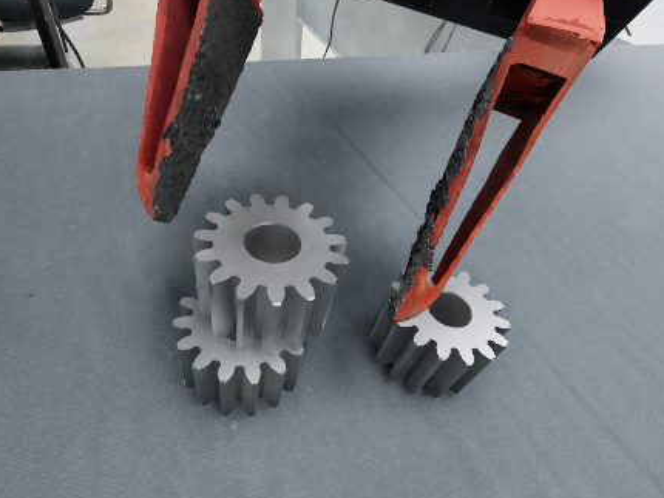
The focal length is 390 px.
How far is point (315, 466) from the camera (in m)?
0.120
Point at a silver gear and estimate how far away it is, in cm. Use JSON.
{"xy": [249, 259], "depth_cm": 10.0}
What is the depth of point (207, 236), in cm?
10.3
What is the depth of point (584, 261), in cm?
19.9
